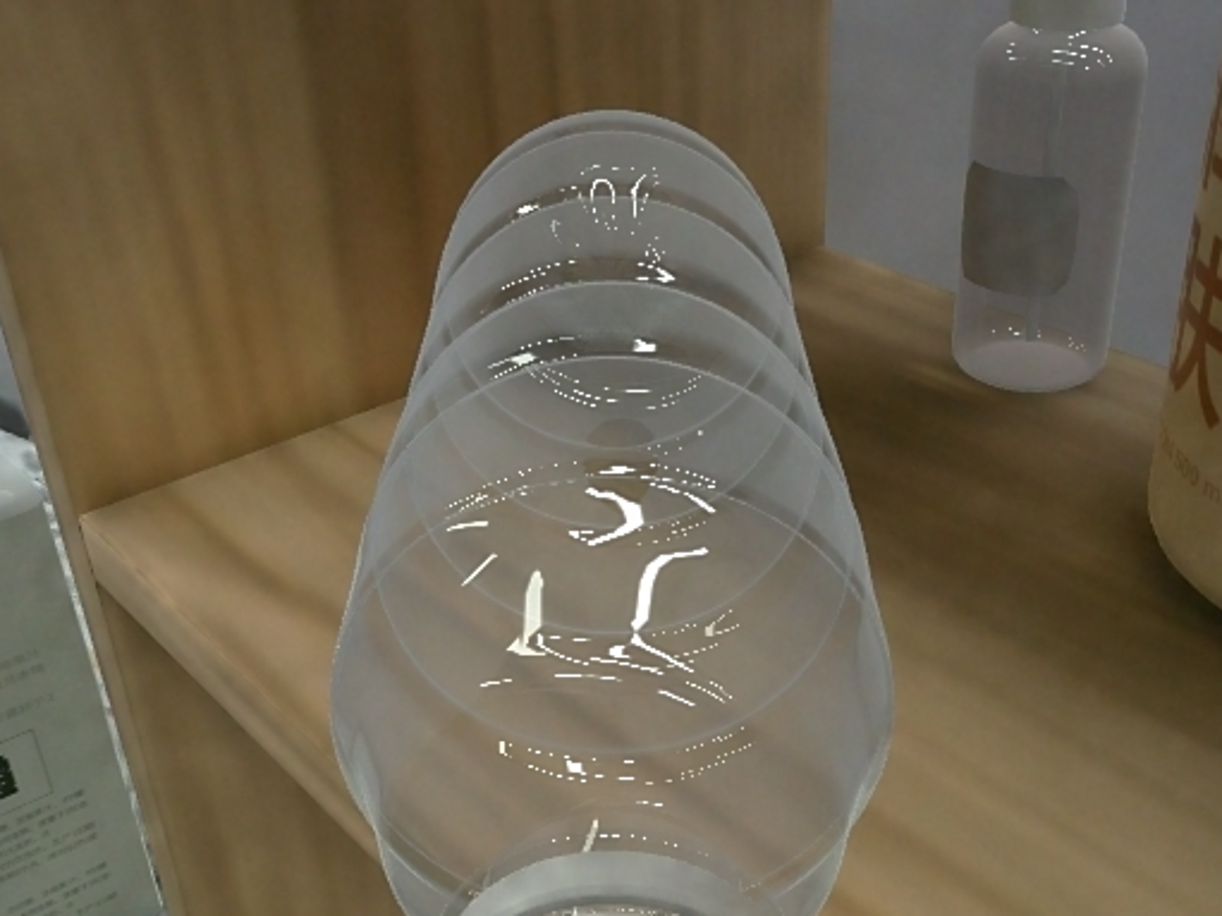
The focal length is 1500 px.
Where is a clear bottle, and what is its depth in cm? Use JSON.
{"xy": [1048, 199], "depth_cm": 28.4}
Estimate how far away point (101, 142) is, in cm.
25.7
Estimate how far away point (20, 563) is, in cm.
41.0
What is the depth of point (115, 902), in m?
0.478
